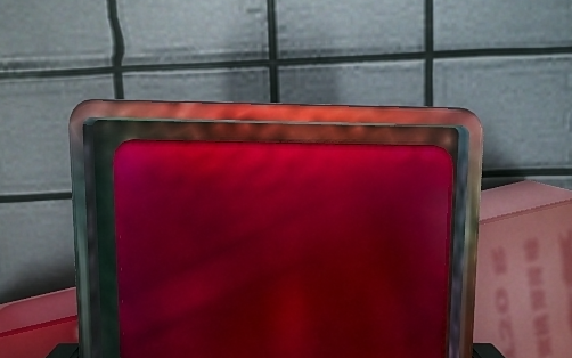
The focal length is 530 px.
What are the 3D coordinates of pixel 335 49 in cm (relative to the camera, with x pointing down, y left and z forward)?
(-4.0, -1.5, 16.6)

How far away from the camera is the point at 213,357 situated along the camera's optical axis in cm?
11.3

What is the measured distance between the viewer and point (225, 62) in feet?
0.540

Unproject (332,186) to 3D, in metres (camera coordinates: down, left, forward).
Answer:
(0.002, -0.009, 0.110)

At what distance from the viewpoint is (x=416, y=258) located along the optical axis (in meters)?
0.112

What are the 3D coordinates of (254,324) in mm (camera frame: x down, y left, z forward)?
(31, 7, 112)

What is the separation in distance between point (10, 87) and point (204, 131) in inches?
3.44

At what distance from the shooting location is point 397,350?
0.373 feet

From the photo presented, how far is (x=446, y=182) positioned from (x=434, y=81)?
0.067m

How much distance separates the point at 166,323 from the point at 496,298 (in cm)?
8.6

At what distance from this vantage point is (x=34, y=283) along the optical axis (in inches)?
6.70

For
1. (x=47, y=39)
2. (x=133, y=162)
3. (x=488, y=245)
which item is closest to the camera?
(x=133, y=162)

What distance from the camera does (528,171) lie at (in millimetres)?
172

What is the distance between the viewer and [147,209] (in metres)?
0.109

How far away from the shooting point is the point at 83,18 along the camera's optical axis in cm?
16.1

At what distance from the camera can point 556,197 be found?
14.4 centimetres

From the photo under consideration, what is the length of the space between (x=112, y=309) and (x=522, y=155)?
0.431 feet

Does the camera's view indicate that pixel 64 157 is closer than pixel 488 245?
No

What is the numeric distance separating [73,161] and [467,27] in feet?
0.404

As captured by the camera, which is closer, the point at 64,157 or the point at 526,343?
the point at 526,343

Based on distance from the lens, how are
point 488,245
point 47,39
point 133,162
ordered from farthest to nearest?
point 47,39 > point 488,245 > point 133,162

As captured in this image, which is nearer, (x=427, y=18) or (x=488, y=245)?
(x=488, y=245)

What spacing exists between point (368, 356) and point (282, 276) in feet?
0.084
